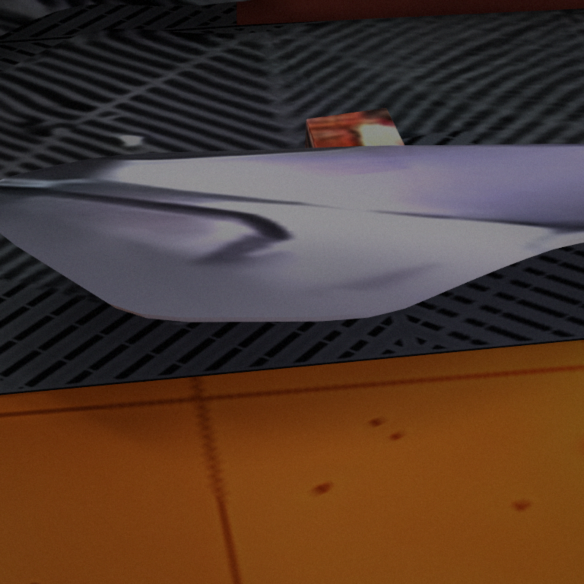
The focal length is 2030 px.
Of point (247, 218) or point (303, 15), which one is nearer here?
point (247, 218)

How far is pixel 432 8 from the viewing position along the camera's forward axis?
137.7 centimetres

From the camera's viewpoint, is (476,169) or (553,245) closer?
(553,245)

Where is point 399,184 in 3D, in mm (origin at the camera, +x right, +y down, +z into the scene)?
(56, -56, 1063)

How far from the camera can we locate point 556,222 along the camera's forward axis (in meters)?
1.031

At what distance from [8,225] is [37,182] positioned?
0.049 metres

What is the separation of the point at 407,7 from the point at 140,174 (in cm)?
38.5

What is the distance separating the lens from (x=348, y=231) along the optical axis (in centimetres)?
100.9

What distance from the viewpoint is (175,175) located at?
105.1cm

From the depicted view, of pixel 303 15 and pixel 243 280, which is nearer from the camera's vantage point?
pixel 243 280

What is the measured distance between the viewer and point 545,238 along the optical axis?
101.5 centimetres

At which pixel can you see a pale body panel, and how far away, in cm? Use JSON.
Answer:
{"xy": [156, 226], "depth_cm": 99.8}

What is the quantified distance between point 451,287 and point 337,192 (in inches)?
3.90

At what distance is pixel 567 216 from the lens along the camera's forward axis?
3.407 feet

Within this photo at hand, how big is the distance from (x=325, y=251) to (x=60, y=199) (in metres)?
0.136

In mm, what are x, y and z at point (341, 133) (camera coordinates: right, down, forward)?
(29, -93, 1188)

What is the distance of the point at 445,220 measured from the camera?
1024mm

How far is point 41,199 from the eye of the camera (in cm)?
101.2
